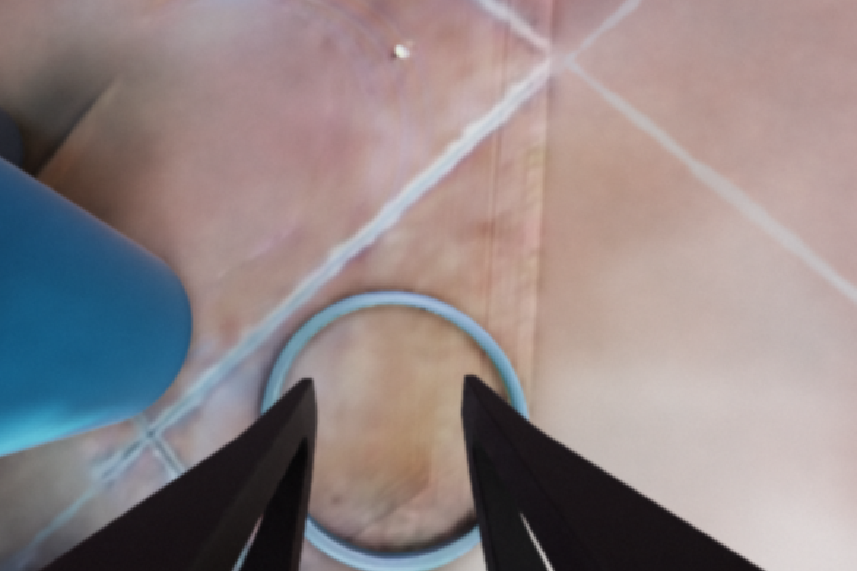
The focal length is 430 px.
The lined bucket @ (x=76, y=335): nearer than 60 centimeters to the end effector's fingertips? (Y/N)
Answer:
Y
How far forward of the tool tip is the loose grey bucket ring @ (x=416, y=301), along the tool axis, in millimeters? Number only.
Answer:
291
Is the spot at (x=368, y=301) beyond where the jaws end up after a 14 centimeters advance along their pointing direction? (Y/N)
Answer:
Y
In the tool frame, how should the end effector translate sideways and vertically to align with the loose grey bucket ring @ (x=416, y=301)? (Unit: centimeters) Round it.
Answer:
right: 3 and down: 14
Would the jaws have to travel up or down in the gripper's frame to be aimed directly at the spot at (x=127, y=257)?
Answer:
down
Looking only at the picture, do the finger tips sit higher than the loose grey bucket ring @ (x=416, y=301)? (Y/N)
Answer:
N
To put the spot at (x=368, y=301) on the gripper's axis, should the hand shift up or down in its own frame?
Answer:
down
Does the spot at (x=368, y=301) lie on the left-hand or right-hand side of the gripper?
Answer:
left
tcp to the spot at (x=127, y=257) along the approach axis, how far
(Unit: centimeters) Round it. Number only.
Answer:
25
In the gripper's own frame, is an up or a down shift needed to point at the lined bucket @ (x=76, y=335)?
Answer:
down
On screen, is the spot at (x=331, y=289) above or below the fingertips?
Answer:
above
